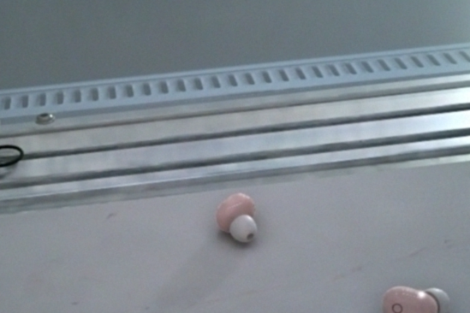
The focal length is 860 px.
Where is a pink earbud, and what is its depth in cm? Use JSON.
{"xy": [405, 309], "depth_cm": 33.6}
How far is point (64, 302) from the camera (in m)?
0.371
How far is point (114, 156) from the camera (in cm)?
47.9
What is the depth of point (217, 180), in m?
0.458
